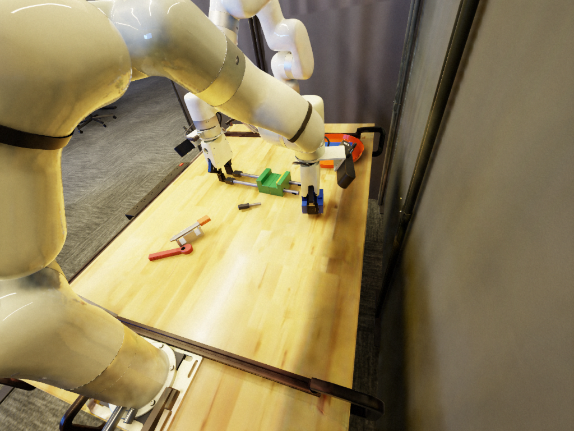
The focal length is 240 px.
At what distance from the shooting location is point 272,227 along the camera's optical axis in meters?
0.72

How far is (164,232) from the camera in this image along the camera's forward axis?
2.514 feet

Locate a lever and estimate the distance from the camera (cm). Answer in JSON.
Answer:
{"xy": [189, 247], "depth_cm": 68.5}

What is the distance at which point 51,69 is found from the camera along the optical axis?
0.17 metres

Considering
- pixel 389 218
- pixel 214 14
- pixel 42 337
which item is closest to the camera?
pixel 42 337

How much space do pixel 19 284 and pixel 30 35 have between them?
24.6 cm

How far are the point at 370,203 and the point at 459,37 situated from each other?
147.7 cm

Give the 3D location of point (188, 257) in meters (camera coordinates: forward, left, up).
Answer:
(0.677, 0.281, -0.120)

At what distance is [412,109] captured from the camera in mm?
1002

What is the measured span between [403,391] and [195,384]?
494mm

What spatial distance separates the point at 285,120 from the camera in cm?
39.1

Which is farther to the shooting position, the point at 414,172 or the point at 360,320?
the point at 360,320

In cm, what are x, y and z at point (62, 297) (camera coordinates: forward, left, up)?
(27.1, 25.6, -9.3)

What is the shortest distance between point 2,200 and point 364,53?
1.50 metres

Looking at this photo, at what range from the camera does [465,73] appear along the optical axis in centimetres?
43.5

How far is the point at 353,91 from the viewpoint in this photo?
1402 millimetres

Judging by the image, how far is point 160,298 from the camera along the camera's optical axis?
0.59 metres

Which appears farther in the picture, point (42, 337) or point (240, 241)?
point (240, 241)
